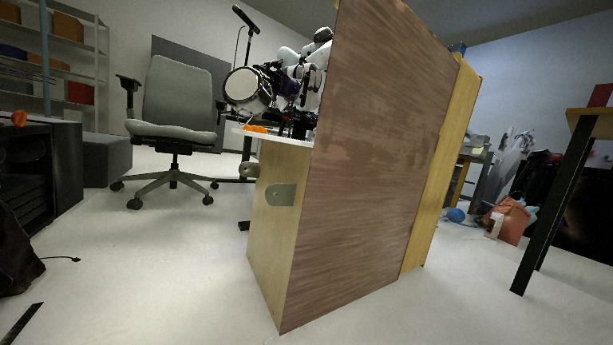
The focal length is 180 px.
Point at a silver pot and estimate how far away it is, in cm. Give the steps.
Location: (236, 85)
Opposite edges: (228, 104), (265, 80)
Size in pixels = √((265 - 228)² + (104 - 80)²) = 44 px
True size ≈ 11.8 cm
Distance = focal length × true size / size in pixels = 180 × 11.8 / 44 = 48.3 cm
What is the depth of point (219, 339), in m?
0.50
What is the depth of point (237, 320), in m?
0.56
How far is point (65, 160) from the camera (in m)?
0.90
